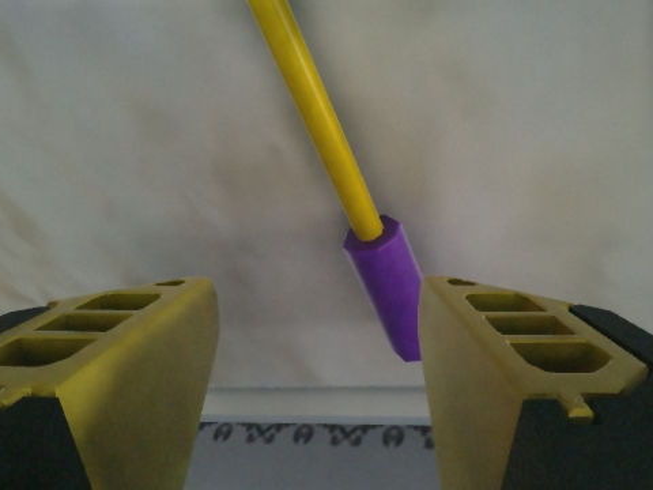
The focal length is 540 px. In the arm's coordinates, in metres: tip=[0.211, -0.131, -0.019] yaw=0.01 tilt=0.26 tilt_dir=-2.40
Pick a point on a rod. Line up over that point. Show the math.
Rod: at (367, 240)
Spot straight below the gripper: (353, 184)
Gap right in the picture ≈ 0.005 m
Gap up in the picture ≈ -0.019 m
Picture right, in the arm's axes = (cos(yaw), sin(yaw)) = (cos(0.01), sin(0.01)) = (1.000, 0.010)
Picture up, in the arm's axes = (-sin(yaw), cos(yaw)) = (-0.010, 1.000)
Move = gap right × picture right + gap up × picture up = 0.005 × (1.000, 0.010) + (-0.019) × (-0.010, 1.000) = (0.005, -0.019) m
Target = tip + move = (0.211, -0.131) + (0.005, -0.019) = (0.216, -0.150) m
Distance to move = √(0.005² + (-0.019)²) = 0.01965 m
Lined up before the move (within 0.02 m)? 0.01965 < 0.02, so yes
